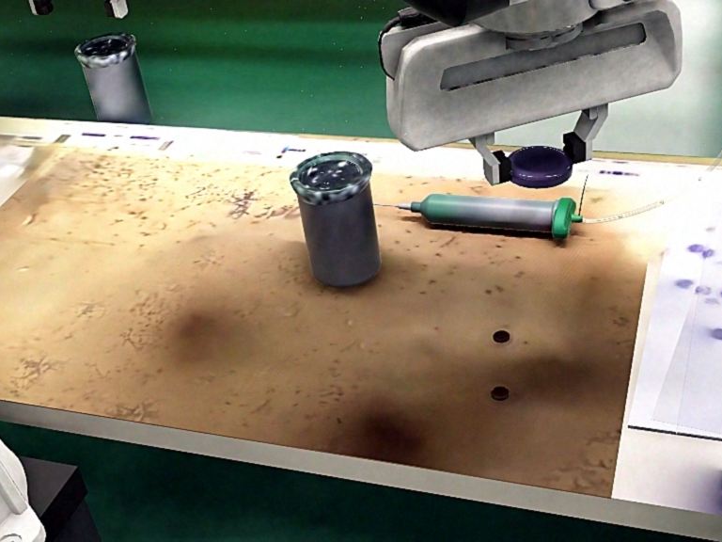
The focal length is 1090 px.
More than 0.4 metres between the camera and the cover at x=530, y=163?
A. Yes
B. No
A. Yes
From where this photo was taken, how far away is the syringe at x=462, y=204?
A. 0.933 metres
B. 0.139 metres
C. 0.262 metres
D. 0.494 metres
A. 0.933 metres
How much distance separates the camera from the spot at pixel x=598, y=533?
A. 3.474 metres
B. 1.625 metres
B. 1.625 metres
